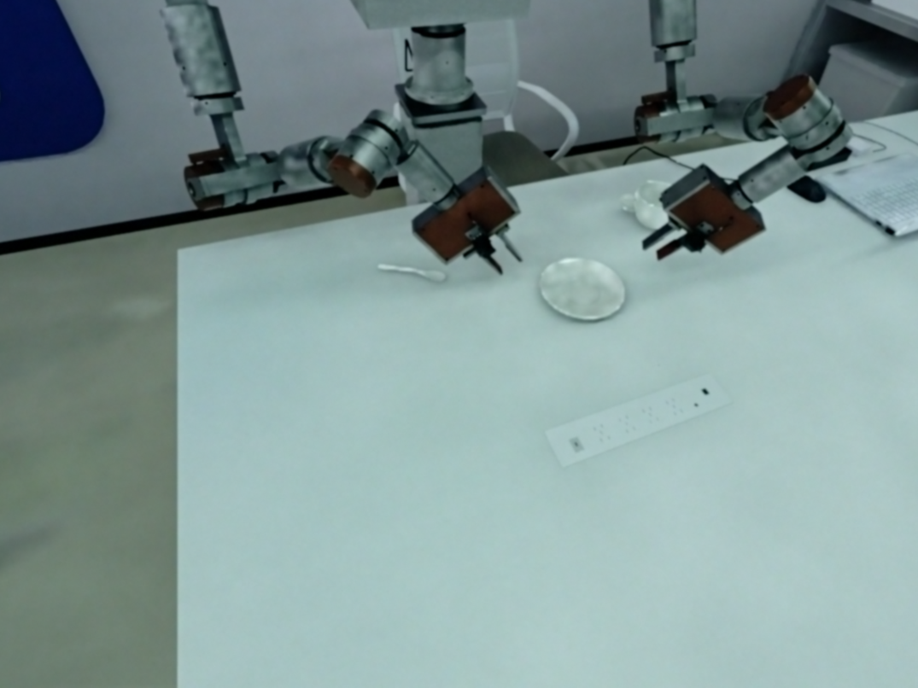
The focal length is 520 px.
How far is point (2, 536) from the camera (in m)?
1.250
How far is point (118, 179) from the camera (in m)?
1.920
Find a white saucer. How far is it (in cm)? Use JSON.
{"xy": [570, 276], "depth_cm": 95.3}
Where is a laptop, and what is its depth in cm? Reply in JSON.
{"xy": [893, 196], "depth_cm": 119.1}
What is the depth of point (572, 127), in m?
1.729
